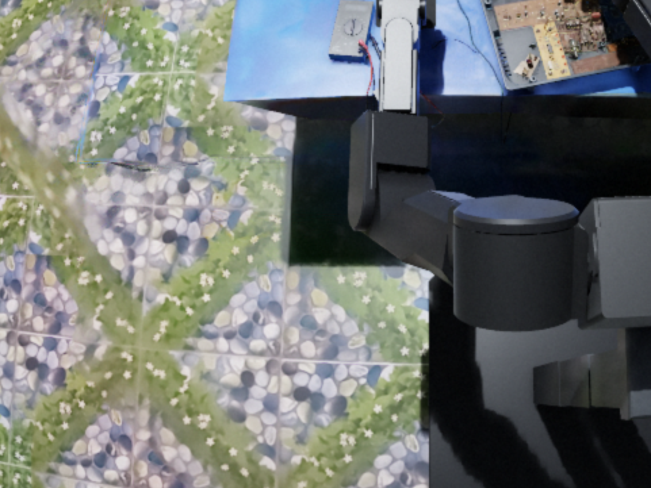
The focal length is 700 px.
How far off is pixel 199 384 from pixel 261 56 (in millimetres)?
948

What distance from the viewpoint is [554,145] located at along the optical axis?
1.82 meters

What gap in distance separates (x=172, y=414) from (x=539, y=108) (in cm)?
123.3

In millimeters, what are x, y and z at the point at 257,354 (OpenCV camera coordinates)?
(-180, 293, 1825)

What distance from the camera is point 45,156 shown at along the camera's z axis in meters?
2.02

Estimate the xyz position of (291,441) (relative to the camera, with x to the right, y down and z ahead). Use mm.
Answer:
(-94, 514, 1771)

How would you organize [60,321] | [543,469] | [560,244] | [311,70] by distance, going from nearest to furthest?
[560,244] < [311,70] < [543,469] < [60,321]

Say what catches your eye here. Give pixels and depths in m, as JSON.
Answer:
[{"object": "multimeter", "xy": [345, 45], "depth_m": 1.209}]

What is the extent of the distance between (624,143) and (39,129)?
174.4 centimetres

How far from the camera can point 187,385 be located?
183.4 centimetres

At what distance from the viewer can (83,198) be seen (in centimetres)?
197.6

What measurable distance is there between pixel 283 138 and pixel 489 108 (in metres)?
0.81

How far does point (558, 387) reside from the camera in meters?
1.14

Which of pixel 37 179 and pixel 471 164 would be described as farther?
pixel 37 179

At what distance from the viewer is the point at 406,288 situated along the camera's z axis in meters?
1.80

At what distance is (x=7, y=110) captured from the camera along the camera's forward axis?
2.07 m

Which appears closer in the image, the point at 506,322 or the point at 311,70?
the point at 506,322

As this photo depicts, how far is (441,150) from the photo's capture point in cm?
185.8
